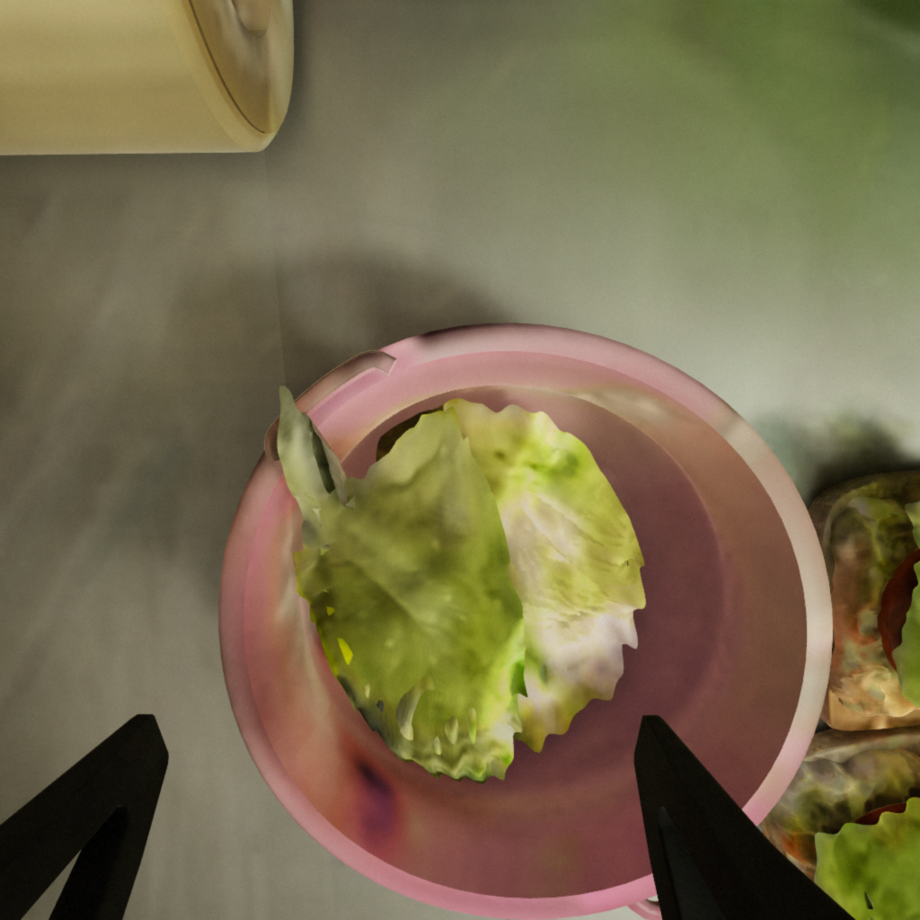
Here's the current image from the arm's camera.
Is the gap between the fingertips and the pale green lettuce @ (449, 708) smaller than 0.04 meters?
Answer: No.
My hand camera: how far up or down to the spot at pixel (887, 333) from my aim? Roughly is fine.
Answer: From the hand camera's perspective, the spot at pixel (887, 333) is offset from the gripper centerline by 0.03 meters up.
Q: in the tool frame, how should the end effector translate to align with the spot at pixel (819, 32)? Roughly is fine.
Answer: Aligning the claw with the spot at pixel (819, 32) in the gripper's own frame takes 0.14 meters to the right and 0.13 meters up.
Under 0.33 meters from my fingertips to the spot at pixel (864, 570)?
Answer: Yes.
